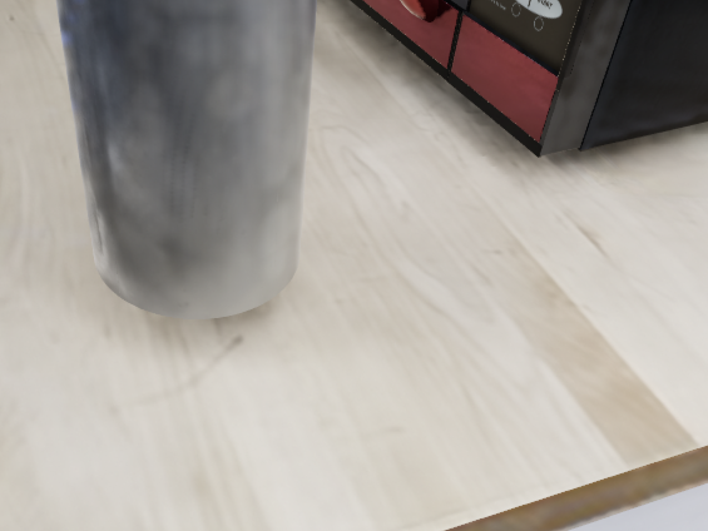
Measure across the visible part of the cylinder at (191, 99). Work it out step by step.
True size ~ 9.6 cm
Edges: (69, 91), (309, 107)
Size in the image = sqrt((309 - 69)**2 + (107 - 91)**2) = 241 px
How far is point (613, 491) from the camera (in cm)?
43.9
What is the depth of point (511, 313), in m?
0.500
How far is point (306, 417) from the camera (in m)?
0.435
